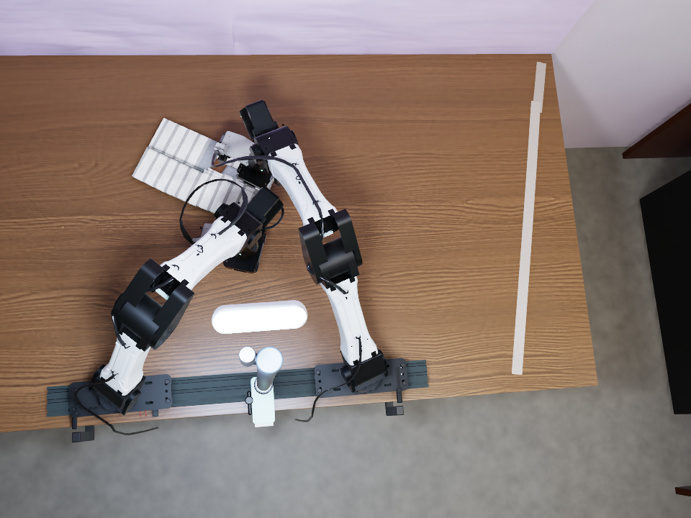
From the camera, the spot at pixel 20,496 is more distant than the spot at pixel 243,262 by 2.1 ft.
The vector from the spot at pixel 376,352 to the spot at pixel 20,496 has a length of 4.4 ft.
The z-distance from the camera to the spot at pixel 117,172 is 5.4 ft.
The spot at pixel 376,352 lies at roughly 4.7 ft from the camera.
